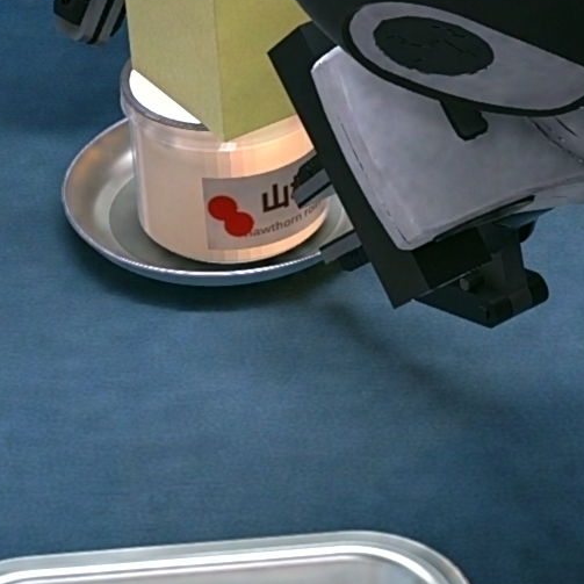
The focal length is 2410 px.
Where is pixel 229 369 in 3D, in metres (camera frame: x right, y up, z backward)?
(-0.024, -0.029, -0.912)

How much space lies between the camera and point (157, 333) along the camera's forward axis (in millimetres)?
933

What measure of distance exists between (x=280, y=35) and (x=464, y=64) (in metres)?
0.270

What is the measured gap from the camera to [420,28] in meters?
0.626

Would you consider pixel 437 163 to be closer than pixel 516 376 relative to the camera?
Yes

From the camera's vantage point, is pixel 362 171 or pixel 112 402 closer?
pixel 362 171

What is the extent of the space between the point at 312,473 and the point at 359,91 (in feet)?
0.639

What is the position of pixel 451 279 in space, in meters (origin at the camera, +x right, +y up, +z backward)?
(0.049, 0.004, -0.734)

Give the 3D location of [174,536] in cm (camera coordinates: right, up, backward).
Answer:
(-4.1, -8.5, -83.6)

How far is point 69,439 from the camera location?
0.883 metres

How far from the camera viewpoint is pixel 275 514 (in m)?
0.843

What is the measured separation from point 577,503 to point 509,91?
23.2cm

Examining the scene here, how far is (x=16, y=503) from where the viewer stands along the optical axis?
2.805 ft

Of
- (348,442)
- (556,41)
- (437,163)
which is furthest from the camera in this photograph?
(348,442)

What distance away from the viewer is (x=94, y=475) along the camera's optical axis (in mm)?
865

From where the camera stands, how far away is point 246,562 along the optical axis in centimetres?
79.7

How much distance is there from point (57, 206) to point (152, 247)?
0.178 feet

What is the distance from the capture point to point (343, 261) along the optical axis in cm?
91.1

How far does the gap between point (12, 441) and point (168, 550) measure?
107mm

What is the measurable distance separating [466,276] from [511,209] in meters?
0.111

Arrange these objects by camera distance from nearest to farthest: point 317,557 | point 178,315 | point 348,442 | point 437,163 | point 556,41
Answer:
1. point 556,41
2. point 437,163
3. point 317,557
4. point 348,442
5. point 178,315

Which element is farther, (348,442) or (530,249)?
(530,249)

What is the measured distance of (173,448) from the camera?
2.871ft
